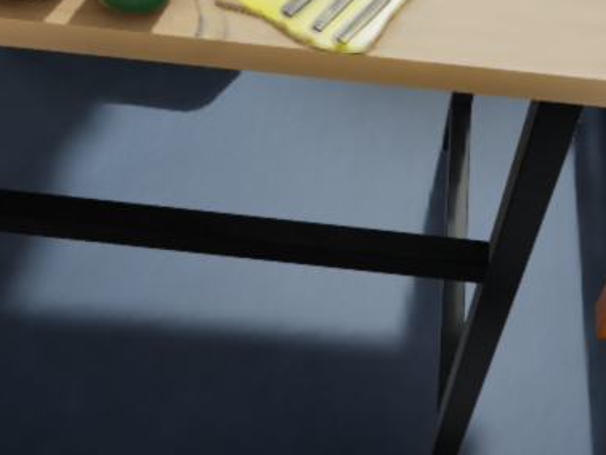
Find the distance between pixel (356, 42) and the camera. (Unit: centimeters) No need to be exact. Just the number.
59

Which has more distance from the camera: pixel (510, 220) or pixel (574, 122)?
pixel (510, 220)

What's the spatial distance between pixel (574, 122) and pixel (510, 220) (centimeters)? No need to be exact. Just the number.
13

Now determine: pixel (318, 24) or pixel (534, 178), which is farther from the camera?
pixel (534, 178)

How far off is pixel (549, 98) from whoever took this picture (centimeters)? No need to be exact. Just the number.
60

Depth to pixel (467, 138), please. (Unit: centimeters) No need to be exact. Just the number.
139

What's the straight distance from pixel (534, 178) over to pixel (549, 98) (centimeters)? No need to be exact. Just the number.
12

